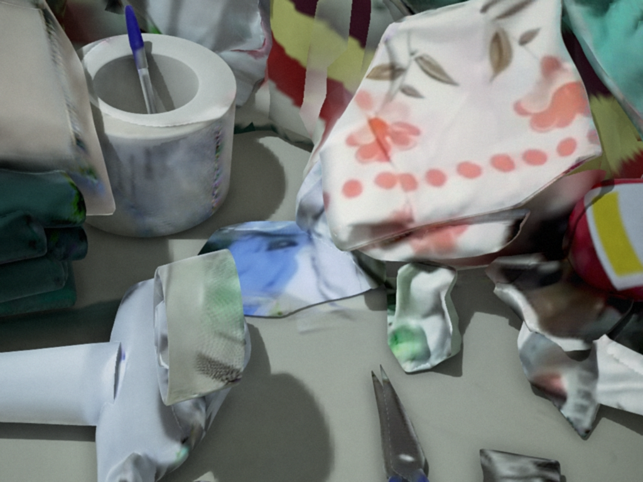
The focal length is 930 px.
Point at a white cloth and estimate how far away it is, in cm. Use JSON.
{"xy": [409, 193], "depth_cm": 62.1}
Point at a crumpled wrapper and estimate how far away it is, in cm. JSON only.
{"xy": [436, 319], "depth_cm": 62.9}
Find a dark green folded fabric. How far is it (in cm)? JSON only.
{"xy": [59, 214], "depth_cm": 53.3}
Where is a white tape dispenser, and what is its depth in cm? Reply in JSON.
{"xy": [172, 368], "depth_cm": 46.7}
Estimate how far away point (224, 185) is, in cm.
70.3
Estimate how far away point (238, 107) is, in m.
0.756
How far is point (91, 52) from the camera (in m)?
0.678
